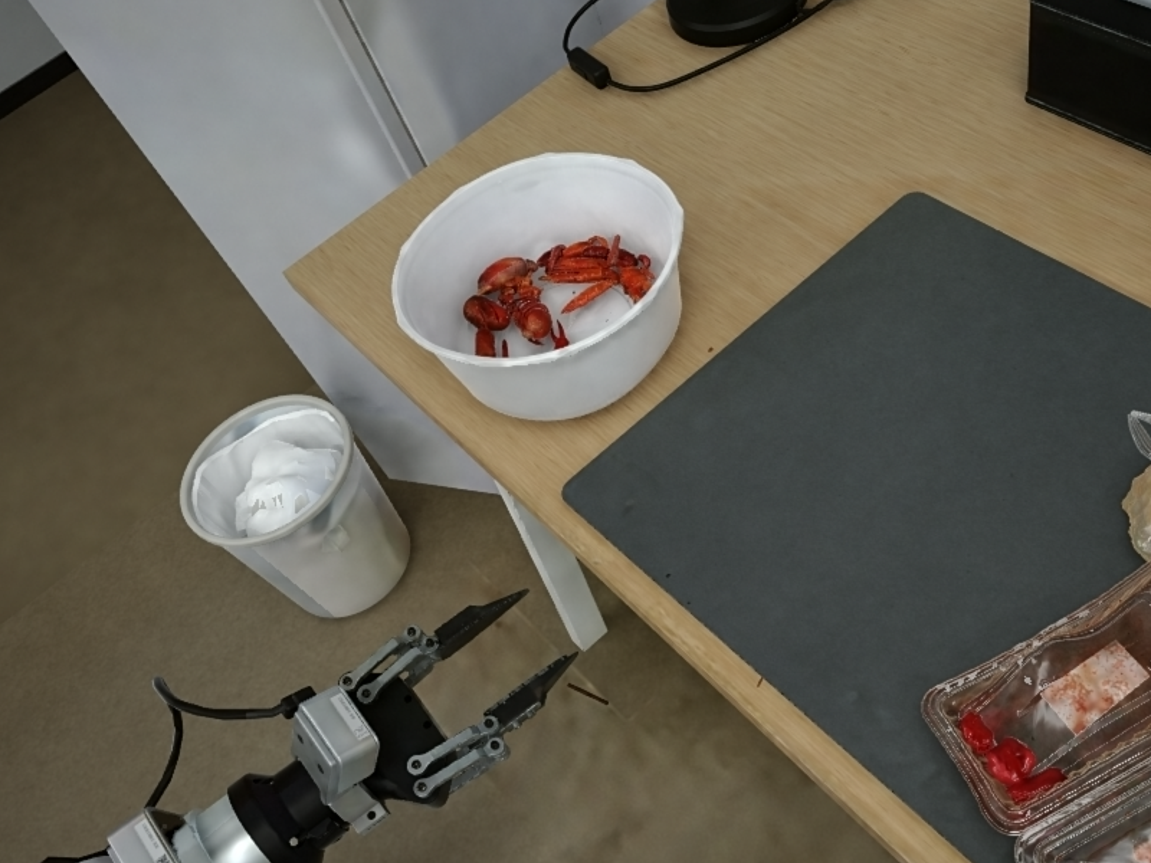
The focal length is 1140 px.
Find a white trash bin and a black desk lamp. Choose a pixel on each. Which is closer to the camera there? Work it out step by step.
White trash bin: pixel (320, 507), depth ≈ 156.6 cm
Black desk lamp: pixel (737, 10), depth ≈ 111.3 cm
Comparison: 111.3 < 156.6
Closer: black desk lamp
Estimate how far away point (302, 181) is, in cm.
132.0
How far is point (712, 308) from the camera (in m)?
0.944
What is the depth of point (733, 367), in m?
0.901
